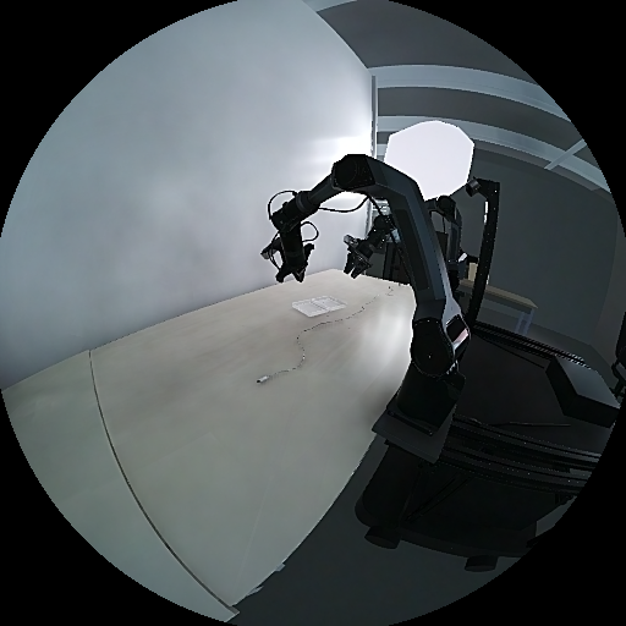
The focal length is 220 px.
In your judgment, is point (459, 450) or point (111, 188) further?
point (111, 188)

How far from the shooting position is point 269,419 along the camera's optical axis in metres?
0.334

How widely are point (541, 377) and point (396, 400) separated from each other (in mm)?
594

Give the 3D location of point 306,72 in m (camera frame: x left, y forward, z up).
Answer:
(0.036, 0.677, 1.279)

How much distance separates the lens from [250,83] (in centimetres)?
51.7

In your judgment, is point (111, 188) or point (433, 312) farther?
point (111, 188)

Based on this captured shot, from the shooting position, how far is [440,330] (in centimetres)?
22.9

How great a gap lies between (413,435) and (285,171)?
3.470 feet

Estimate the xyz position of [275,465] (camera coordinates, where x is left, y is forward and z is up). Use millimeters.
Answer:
(52, 256, -212)

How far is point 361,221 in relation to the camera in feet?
5.483

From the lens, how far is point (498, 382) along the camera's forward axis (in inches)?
16.64

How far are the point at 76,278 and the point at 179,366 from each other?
39.6 cm

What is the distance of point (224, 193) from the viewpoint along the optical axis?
2.197 ft

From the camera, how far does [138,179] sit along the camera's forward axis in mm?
406

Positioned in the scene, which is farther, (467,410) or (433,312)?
(467,410)

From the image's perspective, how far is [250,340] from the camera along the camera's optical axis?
0.565 metres

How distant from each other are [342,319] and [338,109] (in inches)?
53.24
